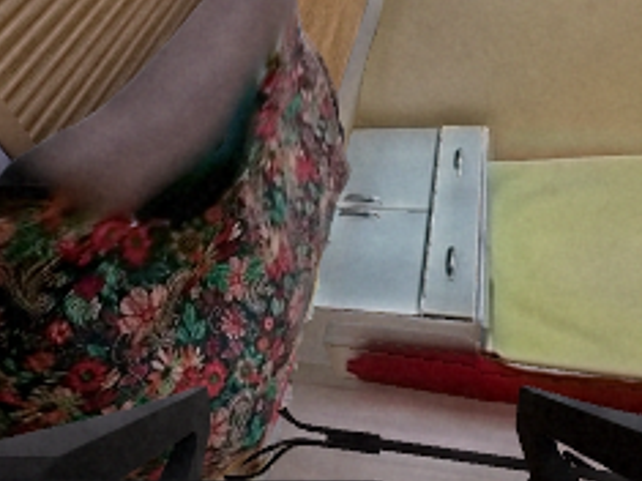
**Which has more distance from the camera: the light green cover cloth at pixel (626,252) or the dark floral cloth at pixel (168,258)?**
light green cover cloth

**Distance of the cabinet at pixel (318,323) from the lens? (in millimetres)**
1607

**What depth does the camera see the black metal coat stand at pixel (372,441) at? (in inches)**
59.7

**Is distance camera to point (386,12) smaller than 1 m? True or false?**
false

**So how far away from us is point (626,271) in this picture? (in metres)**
1.506

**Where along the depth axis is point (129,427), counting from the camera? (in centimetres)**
10.1

